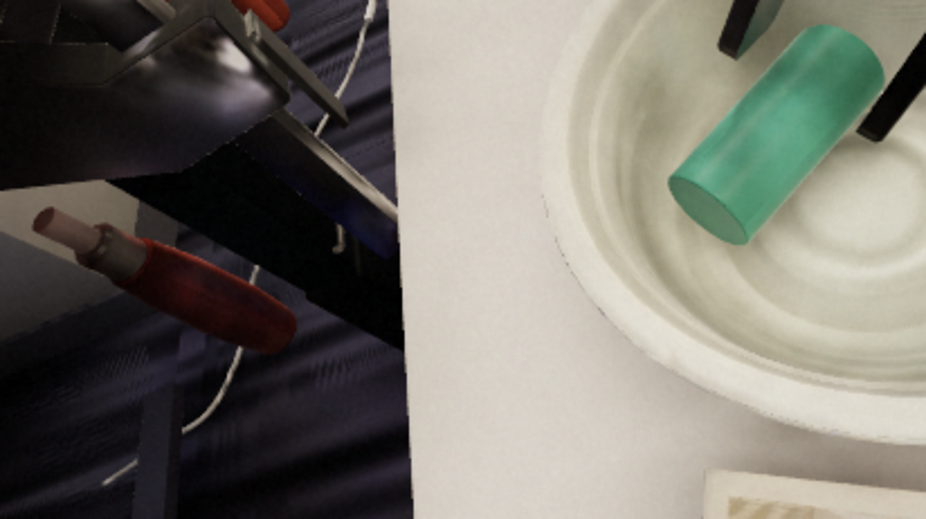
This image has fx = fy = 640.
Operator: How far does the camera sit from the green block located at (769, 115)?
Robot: 17.0 cm
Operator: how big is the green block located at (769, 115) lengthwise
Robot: 6.5 cm
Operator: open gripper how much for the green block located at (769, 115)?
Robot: 2.8 cm
